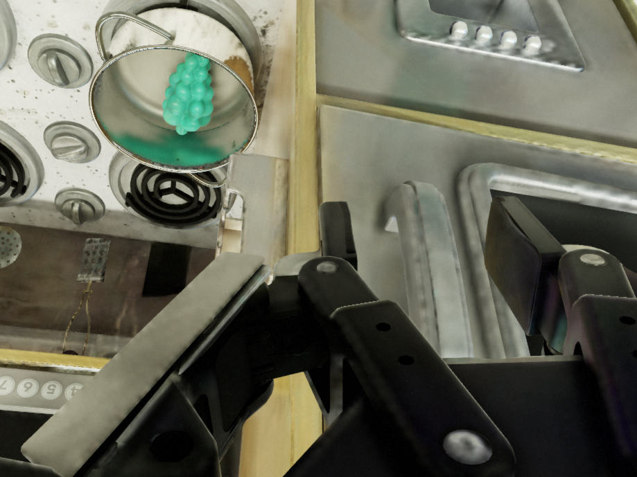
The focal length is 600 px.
Question: How wide is the hob knob seen at column 60, row 146, for grasping purposes? Reply in plain English.
Answer: It's about 3.6cm across.

Question: What depth would a depth sensor at the camera report for the teal toy? Reply in plain English.
Answer: The depth is 49.1cm.

